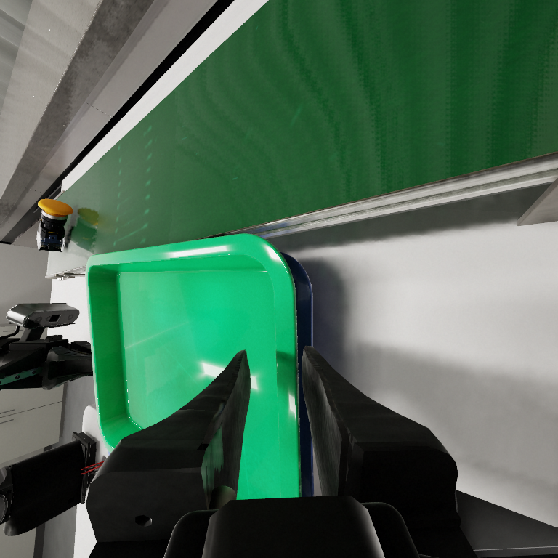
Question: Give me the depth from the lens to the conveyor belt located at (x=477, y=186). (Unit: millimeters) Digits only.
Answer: 91

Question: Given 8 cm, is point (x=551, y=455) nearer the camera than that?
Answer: Nope

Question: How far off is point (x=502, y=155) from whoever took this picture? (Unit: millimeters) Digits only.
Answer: 75

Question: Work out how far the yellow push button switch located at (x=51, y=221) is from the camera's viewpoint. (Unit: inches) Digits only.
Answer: 13.3

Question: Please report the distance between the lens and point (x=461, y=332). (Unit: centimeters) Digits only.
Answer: 13.2

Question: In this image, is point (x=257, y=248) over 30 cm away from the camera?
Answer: Nope

